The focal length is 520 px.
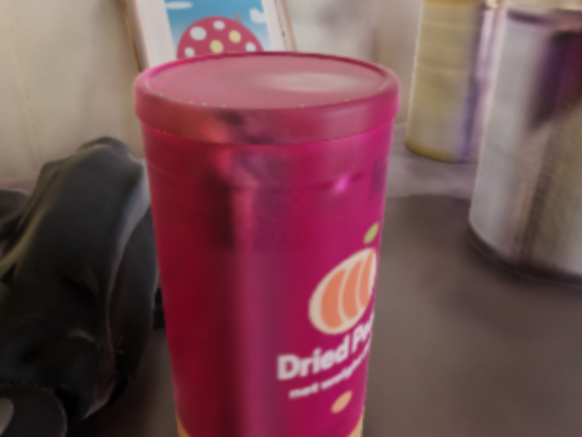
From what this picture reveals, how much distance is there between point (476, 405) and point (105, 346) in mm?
171

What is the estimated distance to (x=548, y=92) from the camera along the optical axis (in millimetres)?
300

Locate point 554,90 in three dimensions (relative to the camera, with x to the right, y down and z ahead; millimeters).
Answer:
(147, -72, 298)

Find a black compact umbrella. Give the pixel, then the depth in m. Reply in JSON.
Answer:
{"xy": [14, 394], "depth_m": 0.182}

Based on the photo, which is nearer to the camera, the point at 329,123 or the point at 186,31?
the point at 329,123

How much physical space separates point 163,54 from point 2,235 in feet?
0.641

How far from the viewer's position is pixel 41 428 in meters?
0.178

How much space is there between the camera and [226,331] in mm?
161

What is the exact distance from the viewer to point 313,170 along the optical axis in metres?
0.137

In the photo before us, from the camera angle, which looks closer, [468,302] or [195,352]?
[195,352]

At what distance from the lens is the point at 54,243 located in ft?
0.789

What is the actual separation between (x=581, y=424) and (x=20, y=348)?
242 mm

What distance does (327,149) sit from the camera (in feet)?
0.444

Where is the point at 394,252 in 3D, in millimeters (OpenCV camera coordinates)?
(72, 24, 372)

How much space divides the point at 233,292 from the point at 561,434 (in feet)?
0.580

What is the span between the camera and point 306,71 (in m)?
0.170

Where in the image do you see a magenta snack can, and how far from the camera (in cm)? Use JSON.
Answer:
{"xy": [289, 245], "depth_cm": 14.6}

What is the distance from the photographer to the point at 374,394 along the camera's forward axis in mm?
257
